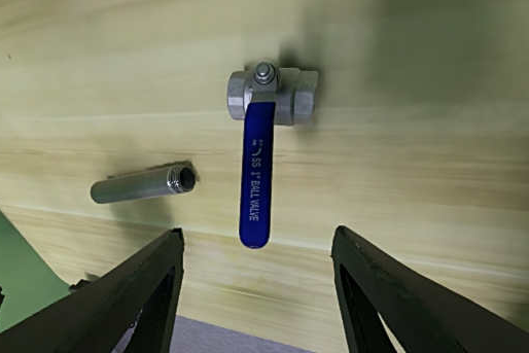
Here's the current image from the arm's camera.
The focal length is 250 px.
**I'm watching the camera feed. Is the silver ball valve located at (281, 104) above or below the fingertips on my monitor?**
In the picture, the silver ball valve located at (281, 104) is above the fingertips.

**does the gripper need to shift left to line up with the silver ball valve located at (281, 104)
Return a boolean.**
false

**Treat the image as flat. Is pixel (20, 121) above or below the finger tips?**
Pixel (20, 121) appears above the finger tips in the image.

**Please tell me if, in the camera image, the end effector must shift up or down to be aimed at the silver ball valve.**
Go up.

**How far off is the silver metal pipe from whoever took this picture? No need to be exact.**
Its depth is about 29 centimetres.

